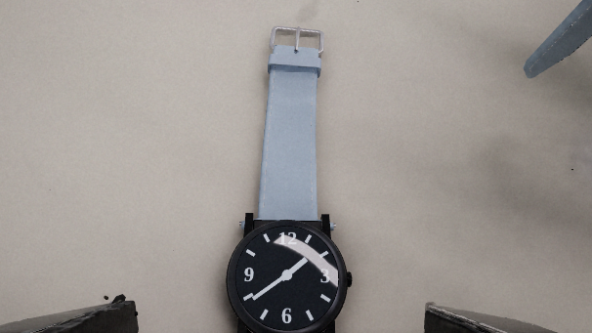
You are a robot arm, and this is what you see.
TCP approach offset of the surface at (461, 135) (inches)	3.3
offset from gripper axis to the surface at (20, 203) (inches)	left 3.6 and up 0.1
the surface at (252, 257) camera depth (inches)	4.8
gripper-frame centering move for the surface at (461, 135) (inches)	right 2.8 and up 1.0
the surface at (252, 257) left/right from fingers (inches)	left 0.3
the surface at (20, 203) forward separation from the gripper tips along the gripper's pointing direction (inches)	2.6
